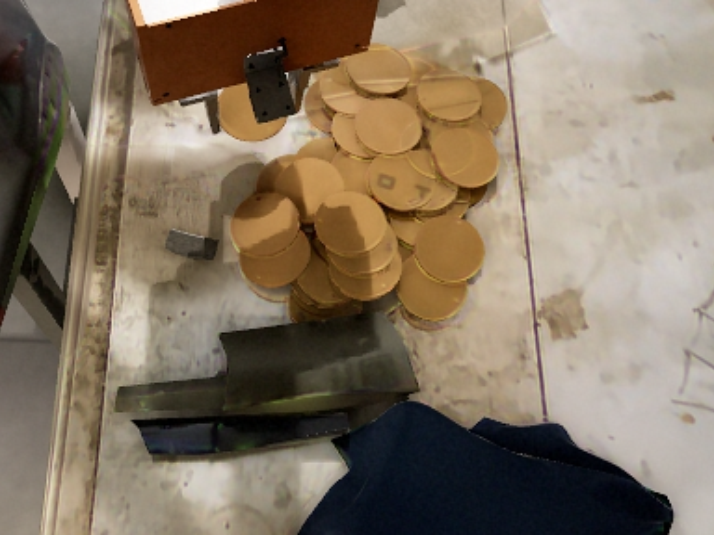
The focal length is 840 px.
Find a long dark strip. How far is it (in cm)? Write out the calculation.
Pixel: (183, 430)
Opposite edges: (141, 437), (347, 431)
Size in pixels = sqrt((347 - 141)**2 + (437 - 431)**2) = 206 px
Actual size ~ 14.8 cm
Depth = focal length * actual size / size in pixels = 840 * 14.8 / 206 = 60.3 cm
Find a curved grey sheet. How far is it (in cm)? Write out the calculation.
Pixel: (272, 359)
Opposite edges: (117, 394), (408, 354)
Size in pixels = sqrt((408 - 117)**2 + (394 - 354)**2) = 294 px
Actual size ~ 21.8 cm
Depth = focal length * actual size / size in pixels = 840 * 21.8 / 294 = 62.3 cm
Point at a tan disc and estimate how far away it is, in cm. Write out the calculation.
Pixel: (406, 192)
Opposite edges: (368, 186), (436, 177)
Size in pixels = sqrt((436 - 368)**2 + (186 - 177)**2) = 69 px
Actual size ~ 5.7 cm
Depth = focal length * actual size / size in pixels = 840 * 5.7 / 69 = 69.4 cm
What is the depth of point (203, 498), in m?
0.60
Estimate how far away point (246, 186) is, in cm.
69.4
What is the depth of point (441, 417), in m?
0.60
